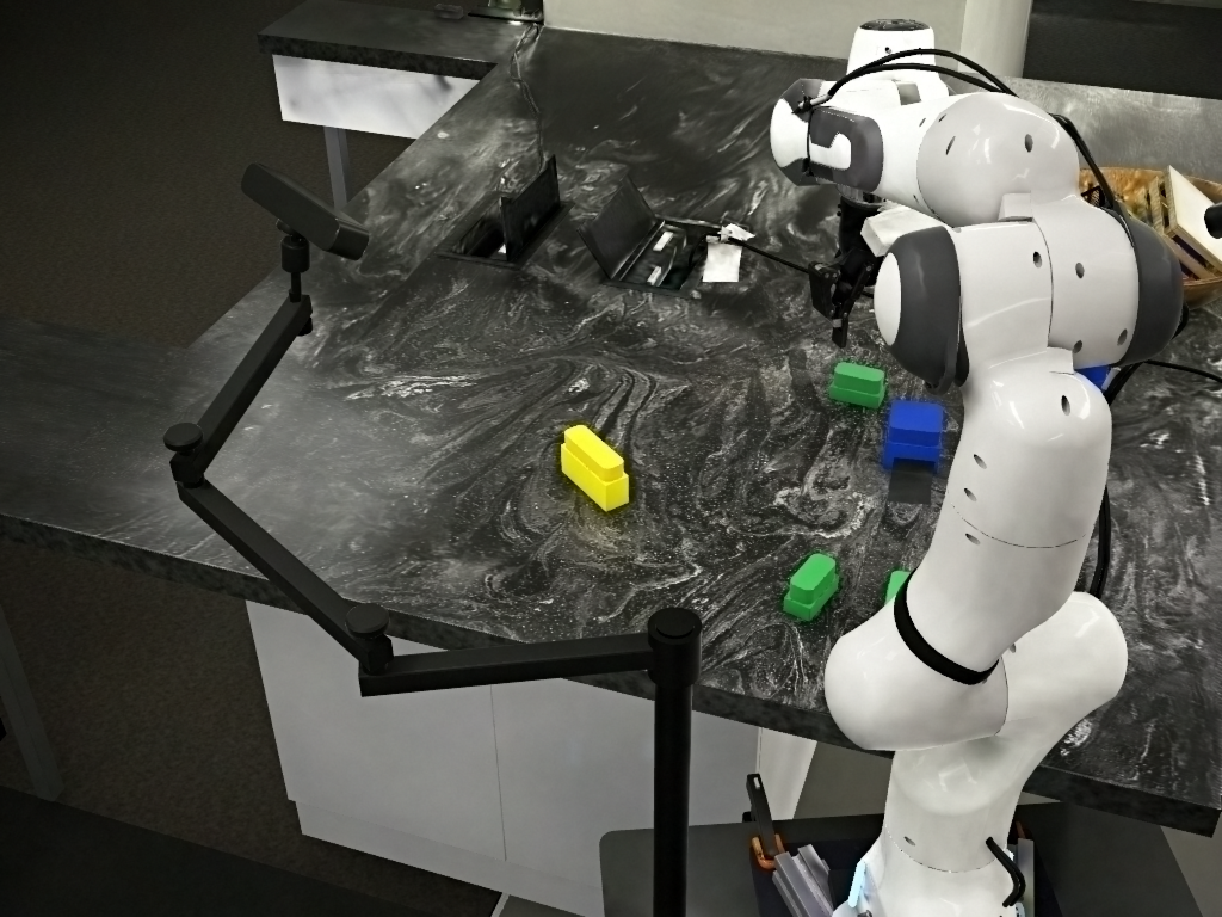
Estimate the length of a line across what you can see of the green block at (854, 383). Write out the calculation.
True size ≈ 6.5 cm
Edges: (834, 379), (885, 391)
Size in pixels = √((885 − 834)² + (391 − 379)²) = 52 px
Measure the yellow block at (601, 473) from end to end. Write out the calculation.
True size ≈ 10.3 cm
Edges: (564, 439), (628, 498)
Size in pixels = √((628 − 564)² + (498 − 439)²) = 87 px
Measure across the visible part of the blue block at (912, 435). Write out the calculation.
True size ≈ 6.2 cm
Edges: (886, 433), (941, 439)
Size in pixels = √((941 − 886)² + (439 − 433)²) = 55 px
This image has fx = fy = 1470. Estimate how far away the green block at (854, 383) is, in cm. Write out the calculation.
Depth = focal length × true size / size in pixels = 1470 × 6.5 / 52 = 183.8 cm
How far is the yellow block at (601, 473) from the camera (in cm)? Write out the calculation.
Depth = focal length × true size / size in pixels = 1470 × 10.3 / 87 = 174.0 cm
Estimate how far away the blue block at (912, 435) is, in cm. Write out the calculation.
Depth = focal length × true size / size in pixels = 1470 × 6.2 / 55 = 165.7 cm
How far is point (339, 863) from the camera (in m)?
2.49
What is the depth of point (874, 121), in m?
1.22
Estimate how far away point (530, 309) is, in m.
2.04
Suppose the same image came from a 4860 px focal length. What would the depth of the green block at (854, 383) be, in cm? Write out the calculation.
Depth = focal length × true size / size in pixels = 4860 × 6.5 / 52 = 607.5 cm
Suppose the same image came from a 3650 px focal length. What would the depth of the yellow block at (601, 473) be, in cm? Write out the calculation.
Depth = focal length × true size / size in pixels = 3650 × 10.3 / 87 = 432.1 cm
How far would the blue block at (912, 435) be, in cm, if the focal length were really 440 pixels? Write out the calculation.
Depth = focal length × true size / size in pixels = 440 × 6.2 / 55 = 49.6 cm
